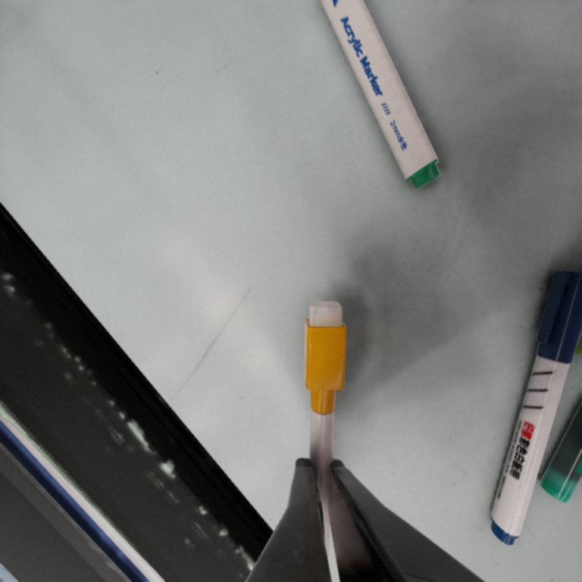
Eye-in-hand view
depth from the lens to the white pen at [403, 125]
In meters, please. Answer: The camera is separated from the white pen at [403, 125] by 0.084 m.
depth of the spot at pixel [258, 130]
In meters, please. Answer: The camera is separated from the spot at pixel [258, 130] by 0.095 m.
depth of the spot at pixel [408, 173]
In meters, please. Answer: The camera is separated from the spot at pixel [408, 173] by 0.091 m.
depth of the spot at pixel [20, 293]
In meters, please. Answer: The camera is separated from the spot at pixel [20, 293] by 0.102 m.
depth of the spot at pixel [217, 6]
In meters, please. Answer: The camera is separated from the spot at pixel [217, 6] by 0.089 m.
